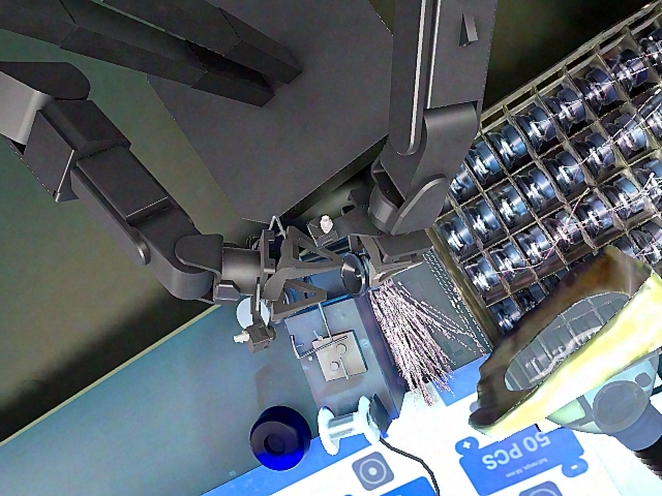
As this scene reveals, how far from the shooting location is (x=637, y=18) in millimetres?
696

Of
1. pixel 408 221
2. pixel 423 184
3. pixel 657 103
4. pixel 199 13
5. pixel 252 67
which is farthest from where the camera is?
pixel 252 67

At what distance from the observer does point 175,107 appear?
58.35 inches

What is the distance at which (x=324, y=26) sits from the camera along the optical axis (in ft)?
4.369

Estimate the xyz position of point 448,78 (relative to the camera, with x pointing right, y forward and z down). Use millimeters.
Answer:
(102, 460, -147)

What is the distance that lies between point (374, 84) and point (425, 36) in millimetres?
908

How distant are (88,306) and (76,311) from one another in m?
0.063

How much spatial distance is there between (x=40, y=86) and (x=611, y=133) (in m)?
0.725

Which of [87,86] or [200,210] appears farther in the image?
[200,210]

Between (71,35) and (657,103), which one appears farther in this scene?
(71,35)

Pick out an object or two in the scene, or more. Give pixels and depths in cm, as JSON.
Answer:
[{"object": "speaker", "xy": [516, 204], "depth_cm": 73.2}]

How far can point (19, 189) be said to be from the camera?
1.994 m

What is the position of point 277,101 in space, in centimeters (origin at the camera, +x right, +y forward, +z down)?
(-14.0, 139.4, -38.4)

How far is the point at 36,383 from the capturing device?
2100mm

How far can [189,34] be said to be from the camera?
0.914 m

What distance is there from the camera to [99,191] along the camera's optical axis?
637mm

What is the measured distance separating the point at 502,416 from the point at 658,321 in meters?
0.180

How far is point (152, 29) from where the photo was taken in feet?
3.133
